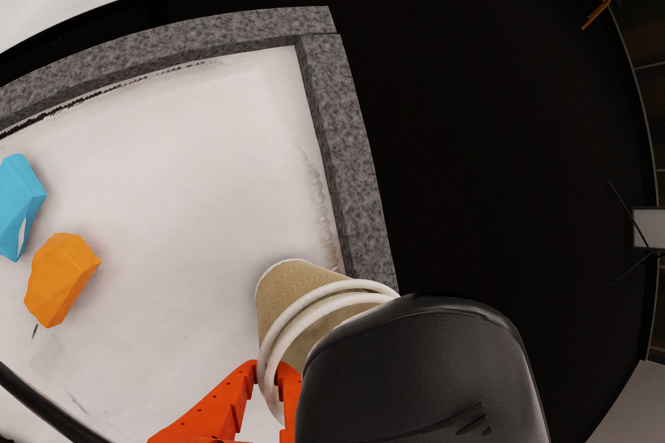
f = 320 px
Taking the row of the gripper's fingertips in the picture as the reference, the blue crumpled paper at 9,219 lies above it.
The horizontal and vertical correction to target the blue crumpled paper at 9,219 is 18.3 centimetres left and 7.3 centimetres up.
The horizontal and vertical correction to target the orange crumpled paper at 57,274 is 13.9 centimetres left and 3.9 centimetres up.
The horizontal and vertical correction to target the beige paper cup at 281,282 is 0.7 centimetres left and 2.8 centimetres up.
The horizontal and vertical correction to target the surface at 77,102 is 16.0 centimetres left and 14.7 centimetres up.
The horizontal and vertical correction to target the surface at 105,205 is 13.2 centimetres left and 7.0 centimetres up.
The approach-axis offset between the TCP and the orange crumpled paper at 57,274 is 0.8 centimetres.
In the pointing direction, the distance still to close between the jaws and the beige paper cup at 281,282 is 3.6 centimetres.
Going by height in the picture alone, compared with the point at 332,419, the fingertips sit higher.
